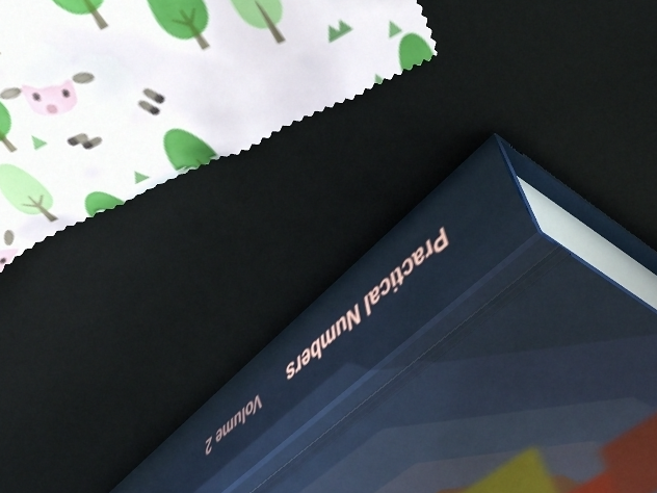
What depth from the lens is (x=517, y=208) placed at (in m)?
0.194

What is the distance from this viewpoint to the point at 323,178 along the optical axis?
22.3cm

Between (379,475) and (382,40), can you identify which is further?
(379,475)

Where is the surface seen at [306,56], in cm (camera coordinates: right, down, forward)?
(-0.5, -4.5, 19.4)

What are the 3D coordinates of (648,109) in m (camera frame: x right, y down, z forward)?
(0.086, -0.037, 0.218)

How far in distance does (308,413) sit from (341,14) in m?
0.108

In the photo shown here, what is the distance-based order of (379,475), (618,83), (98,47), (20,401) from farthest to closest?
(20,401)
(379,475)
(618,83)
(98,47)

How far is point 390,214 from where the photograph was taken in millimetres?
234

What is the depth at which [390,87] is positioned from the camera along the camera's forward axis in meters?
0.206

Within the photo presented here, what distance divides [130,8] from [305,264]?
0.093 meters

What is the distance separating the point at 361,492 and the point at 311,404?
0.042 metres

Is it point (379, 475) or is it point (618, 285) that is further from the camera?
point (379, 475)

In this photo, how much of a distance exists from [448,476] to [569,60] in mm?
127

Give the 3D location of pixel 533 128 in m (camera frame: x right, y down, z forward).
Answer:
(0.055, -0.032, 0.219)

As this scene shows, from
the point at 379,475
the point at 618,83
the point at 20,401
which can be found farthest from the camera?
the point at 20,401

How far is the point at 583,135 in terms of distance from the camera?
222 millimetres

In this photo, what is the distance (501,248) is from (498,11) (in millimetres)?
57

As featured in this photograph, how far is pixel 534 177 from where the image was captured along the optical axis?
22.6 cm

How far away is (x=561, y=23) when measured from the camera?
0.199 m

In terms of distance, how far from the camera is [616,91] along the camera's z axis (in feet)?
0.700

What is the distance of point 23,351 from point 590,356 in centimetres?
17.2

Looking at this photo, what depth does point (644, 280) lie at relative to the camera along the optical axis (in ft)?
0.797
